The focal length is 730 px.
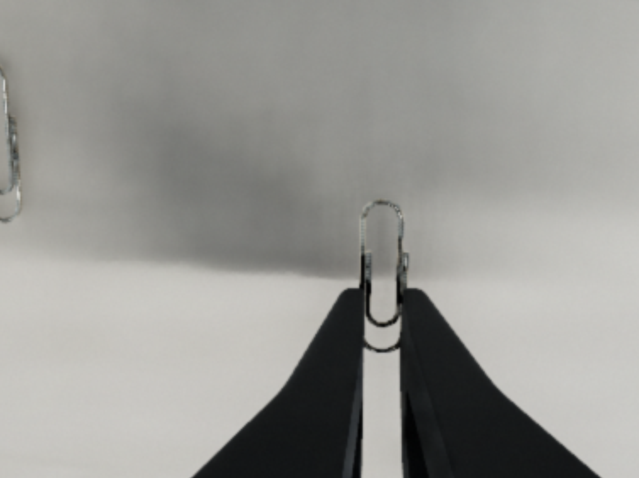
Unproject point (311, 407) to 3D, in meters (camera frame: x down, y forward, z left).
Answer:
(0.016, 0.075, 0.001)

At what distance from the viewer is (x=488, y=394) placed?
76 mm

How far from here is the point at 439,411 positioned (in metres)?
0.073

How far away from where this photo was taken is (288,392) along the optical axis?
78 mm

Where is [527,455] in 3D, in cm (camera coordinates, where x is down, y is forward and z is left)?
(1.9, 6.5, -1.8)

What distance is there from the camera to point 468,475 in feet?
0.206

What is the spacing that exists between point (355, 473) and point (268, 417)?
0.104 feet

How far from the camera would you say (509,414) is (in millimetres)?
72

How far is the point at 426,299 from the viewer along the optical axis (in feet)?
0.344

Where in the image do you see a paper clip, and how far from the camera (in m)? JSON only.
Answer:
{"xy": [399, 290], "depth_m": 0.109}

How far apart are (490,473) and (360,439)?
0.041m

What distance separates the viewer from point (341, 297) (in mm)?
106

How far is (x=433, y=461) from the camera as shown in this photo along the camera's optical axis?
0.249 feet

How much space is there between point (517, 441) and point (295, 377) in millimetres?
25
